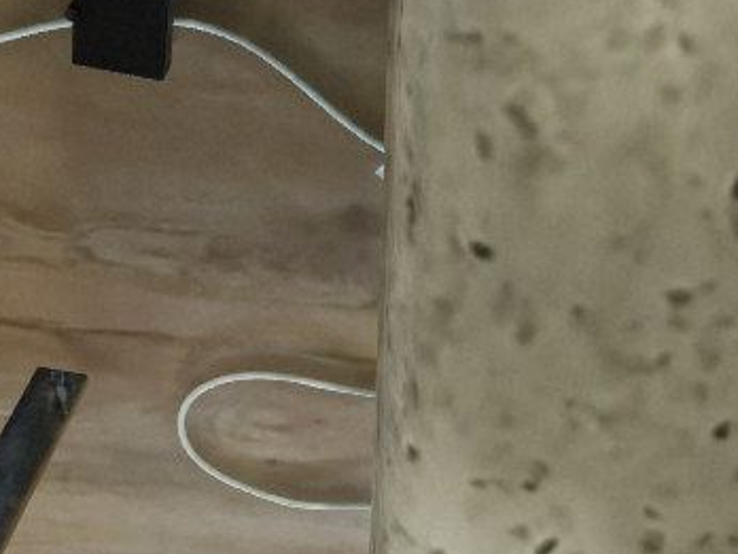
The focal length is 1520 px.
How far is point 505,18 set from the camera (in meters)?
0.145

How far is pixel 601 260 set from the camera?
6.22 inches

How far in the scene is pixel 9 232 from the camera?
1226 mm

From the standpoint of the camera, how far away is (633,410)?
168mm

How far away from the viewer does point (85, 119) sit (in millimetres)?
1159

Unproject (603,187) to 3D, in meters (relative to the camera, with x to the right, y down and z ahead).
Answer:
(0.024, -0.009, 0.153)

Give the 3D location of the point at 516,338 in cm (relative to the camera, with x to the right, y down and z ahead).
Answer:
(1.6, 0.7, 16.5)

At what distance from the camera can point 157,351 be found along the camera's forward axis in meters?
1.271

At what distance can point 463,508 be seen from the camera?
180 mm

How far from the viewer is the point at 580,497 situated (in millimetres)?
177

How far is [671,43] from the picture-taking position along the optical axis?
14.4cm
